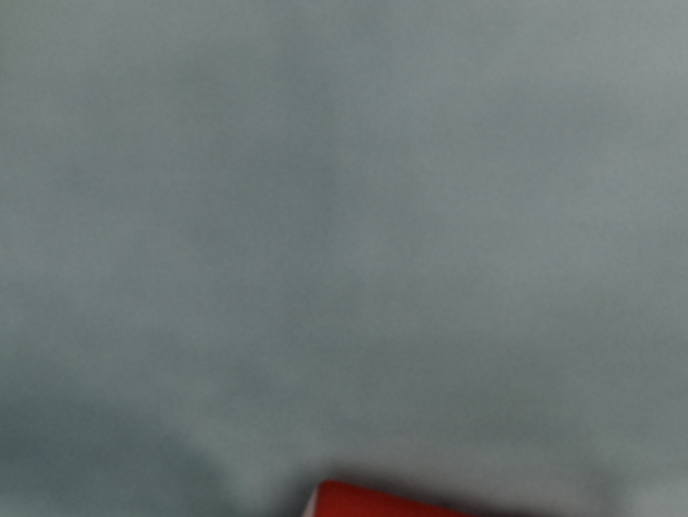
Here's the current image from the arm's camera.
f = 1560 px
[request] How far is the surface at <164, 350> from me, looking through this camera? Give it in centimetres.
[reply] 11.9 cm
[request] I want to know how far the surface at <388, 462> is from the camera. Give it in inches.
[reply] 4.9 in
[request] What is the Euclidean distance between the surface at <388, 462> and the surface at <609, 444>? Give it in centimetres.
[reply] 1.8 cm
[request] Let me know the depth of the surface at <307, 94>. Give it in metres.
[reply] 0.101 m
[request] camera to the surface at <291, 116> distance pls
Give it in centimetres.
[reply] 10.3 cm
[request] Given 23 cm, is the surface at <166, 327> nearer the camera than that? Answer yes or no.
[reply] yes
